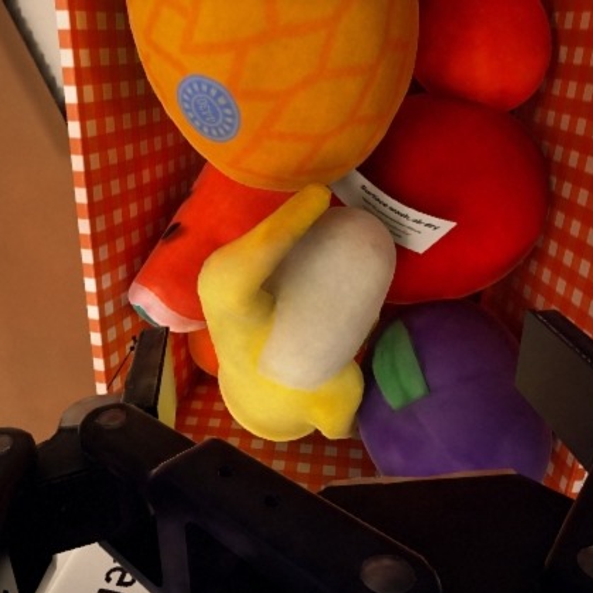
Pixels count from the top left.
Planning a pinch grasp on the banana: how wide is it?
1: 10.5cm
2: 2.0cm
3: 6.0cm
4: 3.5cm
3
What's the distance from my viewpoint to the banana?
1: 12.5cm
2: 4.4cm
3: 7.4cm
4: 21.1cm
4
